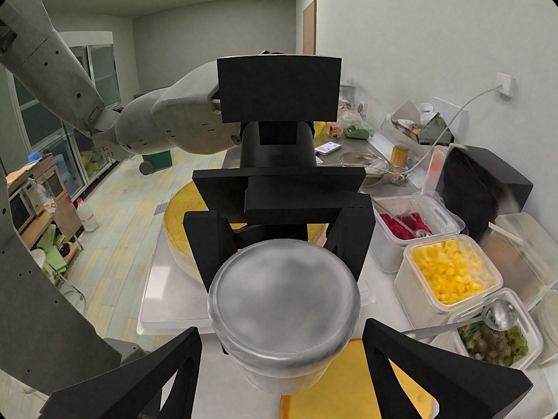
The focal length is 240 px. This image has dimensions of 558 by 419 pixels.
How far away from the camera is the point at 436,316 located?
0.306 m

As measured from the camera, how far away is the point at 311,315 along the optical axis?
0.078m

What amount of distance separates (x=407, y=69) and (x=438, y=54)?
252 millimetres

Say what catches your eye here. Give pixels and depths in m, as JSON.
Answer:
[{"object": "yellow diced fruit tub", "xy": [406, 283], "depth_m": 0.390}, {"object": "green fruit tub", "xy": [513, 297], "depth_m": 0.275}, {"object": "steel serving spoon", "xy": [502, 311], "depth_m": 0.271}]

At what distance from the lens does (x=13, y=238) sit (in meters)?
0.183

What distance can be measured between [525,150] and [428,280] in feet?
1.601

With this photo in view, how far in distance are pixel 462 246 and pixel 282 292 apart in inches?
19.85

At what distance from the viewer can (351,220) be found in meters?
0.120

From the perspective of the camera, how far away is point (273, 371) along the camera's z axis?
0.220 ft

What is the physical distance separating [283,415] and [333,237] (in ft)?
0.936

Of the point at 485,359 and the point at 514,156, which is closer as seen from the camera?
the point at 485,359

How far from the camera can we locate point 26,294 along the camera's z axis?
0.629 ft

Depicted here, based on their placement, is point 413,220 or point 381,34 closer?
point 413,220

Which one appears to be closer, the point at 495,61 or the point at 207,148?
the point at 207,148

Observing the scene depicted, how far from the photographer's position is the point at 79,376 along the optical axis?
0.249 metres

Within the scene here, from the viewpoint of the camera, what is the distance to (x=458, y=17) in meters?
0.469

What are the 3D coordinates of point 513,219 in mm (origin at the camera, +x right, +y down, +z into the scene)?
(540, 22, 356)

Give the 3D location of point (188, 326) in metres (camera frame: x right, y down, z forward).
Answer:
(-0.109, 0.141, 0.248)
